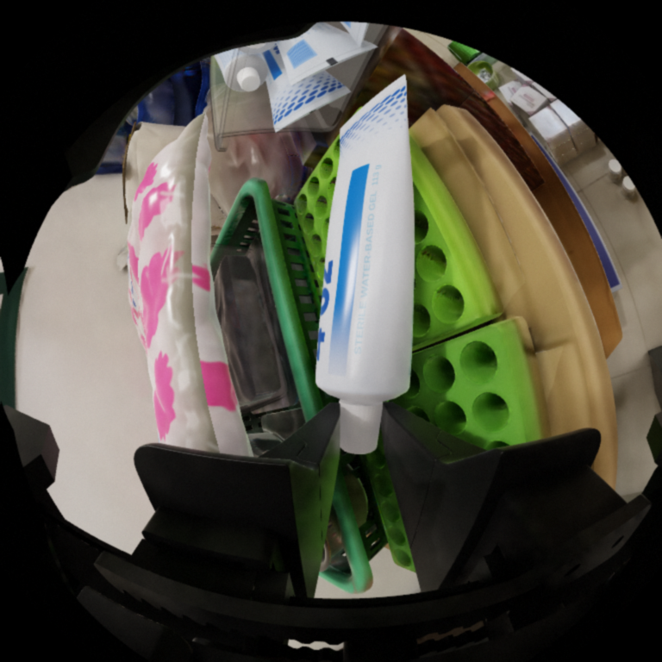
Given the spot at [402, 43] and the spot at [409, 436], return the one farther from the camera. Reply in plain English.
That would be the spot at [402, 43].
camera to the white tube @ [346, 352] distance pls
Reply in plain English.
It's roughly 0.092 meters from the lens.
how far between the spot at [380, 103] and the white tube @ [346, 352]
Reply in plain English.
Somewhere around 0.119 meters.
